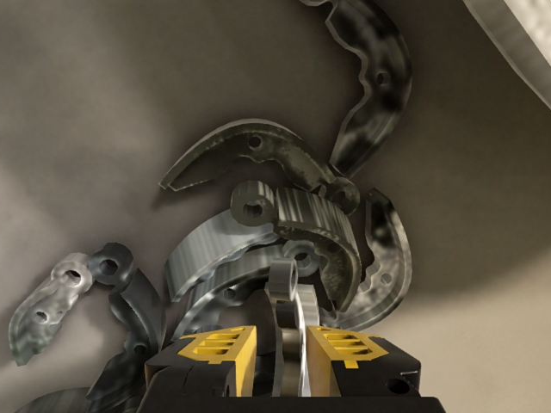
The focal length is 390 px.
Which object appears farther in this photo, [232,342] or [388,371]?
[232,342]

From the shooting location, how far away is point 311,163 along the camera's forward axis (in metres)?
0.162

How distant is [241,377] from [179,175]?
0.265 feet

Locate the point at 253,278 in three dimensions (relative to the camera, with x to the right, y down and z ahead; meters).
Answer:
(-0.010, 0.033, 0.175)

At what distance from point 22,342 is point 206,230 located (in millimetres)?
95

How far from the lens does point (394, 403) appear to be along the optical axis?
0.087 m

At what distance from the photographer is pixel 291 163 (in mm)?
161

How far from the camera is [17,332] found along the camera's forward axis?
0.166 meters

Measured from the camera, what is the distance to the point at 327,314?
190 millimetres

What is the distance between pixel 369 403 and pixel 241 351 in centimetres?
4.9

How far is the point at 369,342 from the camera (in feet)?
0.442

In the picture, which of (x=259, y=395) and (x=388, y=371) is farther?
(x=259, y=395)

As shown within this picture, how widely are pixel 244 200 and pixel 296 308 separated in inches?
2.07

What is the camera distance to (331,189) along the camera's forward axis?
166 mm

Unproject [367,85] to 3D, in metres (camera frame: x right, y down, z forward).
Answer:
(0.037, -0.049, 0.157)

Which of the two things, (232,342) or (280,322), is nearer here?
(232,342)

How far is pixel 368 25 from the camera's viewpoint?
0.148 metres
